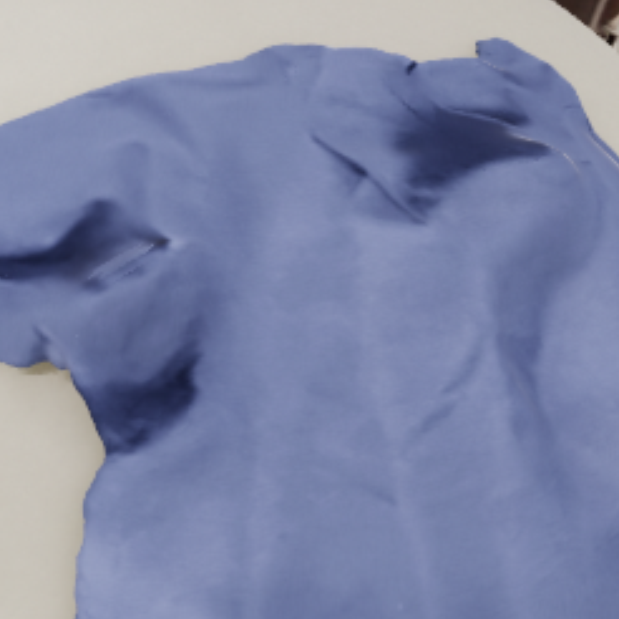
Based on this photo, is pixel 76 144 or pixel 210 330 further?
pixel 76 144

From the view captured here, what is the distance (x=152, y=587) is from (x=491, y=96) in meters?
0.29

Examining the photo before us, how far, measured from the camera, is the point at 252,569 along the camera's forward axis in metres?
0.16

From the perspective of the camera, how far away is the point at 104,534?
0.16 metres

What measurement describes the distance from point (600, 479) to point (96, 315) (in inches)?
7.77

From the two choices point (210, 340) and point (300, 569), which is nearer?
point (300, 569)

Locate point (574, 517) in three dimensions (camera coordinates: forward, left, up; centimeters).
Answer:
(16.8, -9.9, -7.7)

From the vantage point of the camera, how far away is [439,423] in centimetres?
17.6

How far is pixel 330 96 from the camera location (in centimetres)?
25.6

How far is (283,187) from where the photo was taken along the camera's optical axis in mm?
224

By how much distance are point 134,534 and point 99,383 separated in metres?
0.06

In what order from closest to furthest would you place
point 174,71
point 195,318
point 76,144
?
point 195,318 < point 76,144 < point 174,71

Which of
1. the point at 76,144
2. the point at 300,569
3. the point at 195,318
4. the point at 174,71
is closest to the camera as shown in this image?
the point at 300,569

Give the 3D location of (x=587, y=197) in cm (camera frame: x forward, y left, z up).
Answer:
(21.5, -12.8, 5.1)

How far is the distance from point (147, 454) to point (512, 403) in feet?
0.43

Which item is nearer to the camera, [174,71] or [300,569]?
[300,569]

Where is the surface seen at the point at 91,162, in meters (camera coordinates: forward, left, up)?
(0.232, 0.105, 0.071)

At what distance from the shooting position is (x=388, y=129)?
0.25m

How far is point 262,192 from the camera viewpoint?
22.4 centimetres

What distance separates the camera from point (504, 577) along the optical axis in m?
0.15

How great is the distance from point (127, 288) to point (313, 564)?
0.364 feet

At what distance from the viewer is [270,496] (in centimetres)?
16.7
